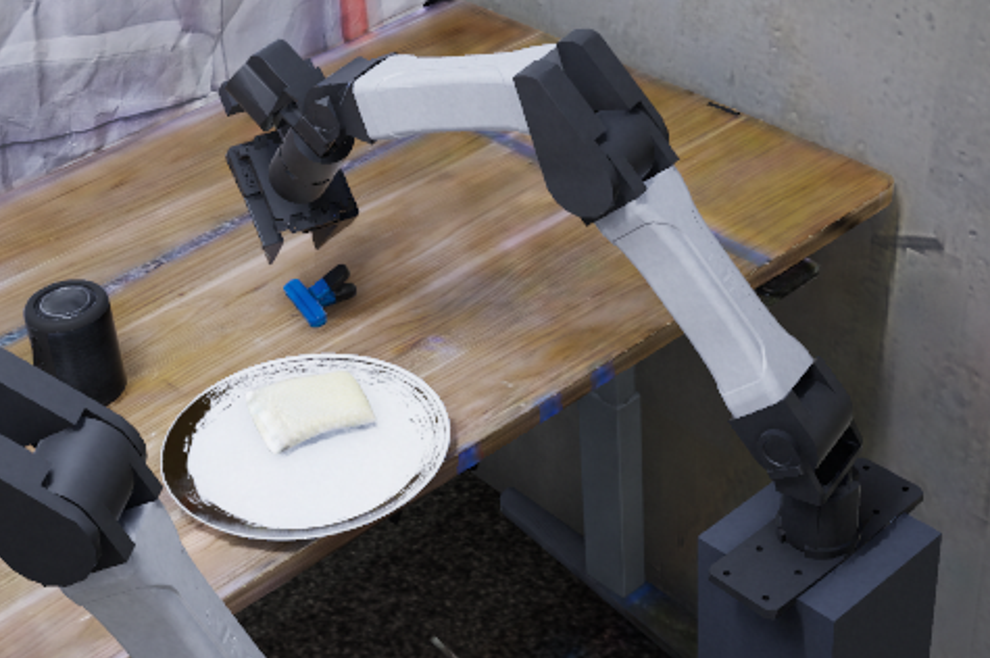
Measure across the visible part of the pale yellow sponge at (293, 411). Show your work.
Actual size ~ 10.5 cm
Edge pixels: (254, 425), (362, 388)
Size in pixels = sqrt((362 - 254)**2 + (425 - 388)**2) = 114 px
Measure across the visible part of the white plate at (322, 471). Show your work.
Actual size ~ 26.0 cm
Edge pixels: (163, 446), (447, 446)
Size in pixels = 447 - 163 = 284 px
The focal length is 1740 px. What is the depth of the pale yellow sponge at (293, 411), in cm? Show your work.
Depth = focal length * actual size / size in pixels = 1740 * 10.5 / 114 = 160.3 cm
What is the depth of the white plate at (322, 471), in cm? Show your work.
Depth = focal length * actual size / size in pixels = 1740 * 26.0 / 284 = 159.3 cm
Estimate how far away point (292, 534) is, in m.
1.471
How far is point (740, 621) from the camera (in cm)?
144.9
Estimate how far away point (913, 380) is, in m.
1.985
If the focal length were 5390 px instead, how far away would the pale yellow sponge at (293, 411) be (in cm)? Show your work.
Depth = focal length * actual size / size in pixels = 5390 * 10.5 / 114 = 496.4 cm
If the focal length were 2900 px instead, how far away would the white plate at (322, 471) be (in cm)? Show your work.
Depth = focal length * actual size / size in pixels = 2900 * 26.0 / 284 = 265.5 cm
